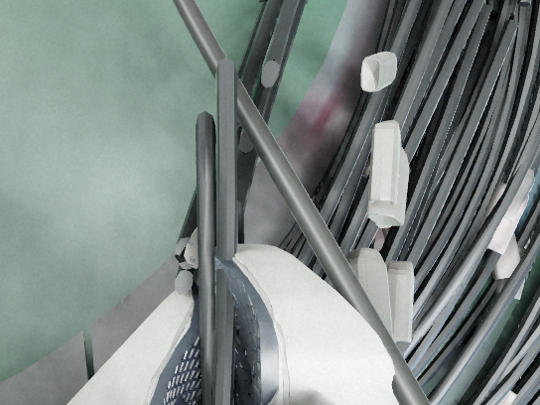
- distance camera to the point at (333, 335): 0.086m.
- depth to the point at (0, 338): 0.168m.
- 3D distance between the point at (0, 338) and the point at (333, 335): 0.120m.
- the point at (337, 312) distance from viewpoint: 0.088m.
